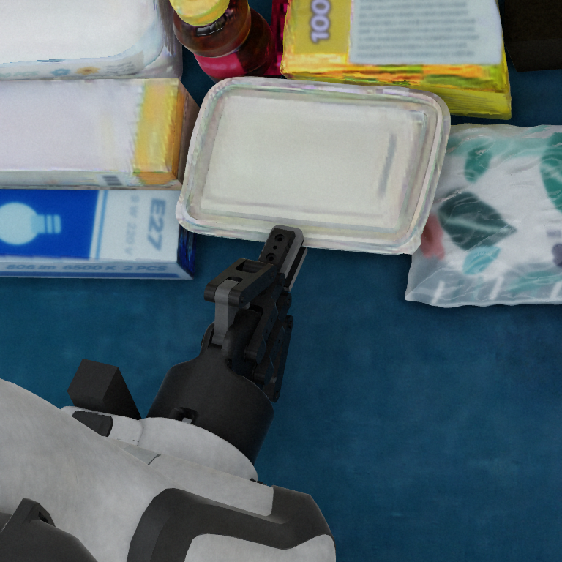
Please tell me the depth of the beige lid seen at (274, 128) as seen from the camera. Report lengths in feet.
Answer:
5.0
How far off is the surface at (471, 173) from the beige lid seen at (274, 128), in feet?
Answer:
0.5
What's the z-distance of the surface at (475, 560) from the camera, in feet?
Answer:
4.8
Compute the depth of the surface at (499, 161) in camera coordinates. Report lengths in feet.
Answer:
5.0
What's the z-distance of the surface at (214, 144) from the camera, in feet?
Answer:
5.1
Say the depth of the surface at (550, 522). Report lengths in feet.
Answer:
4.8
